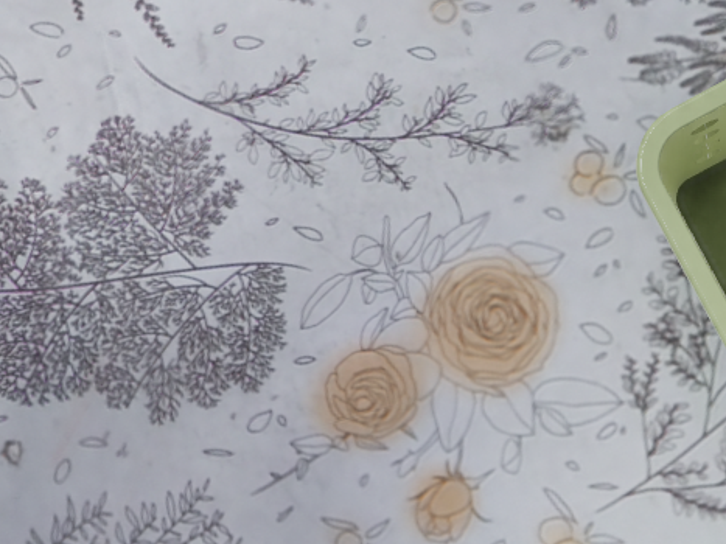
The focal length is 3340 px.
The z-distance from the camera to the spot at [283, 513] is 977 millimeters.
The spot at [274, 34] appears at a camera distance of 990 millimeters.
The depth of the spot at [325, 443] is 978 millimeters.
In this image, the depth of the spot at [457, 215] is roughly 980 millimeters.
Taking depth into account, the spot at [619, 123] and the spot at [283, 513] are 151 millimeters apart.
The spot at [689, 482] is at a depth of 968 millimeters.
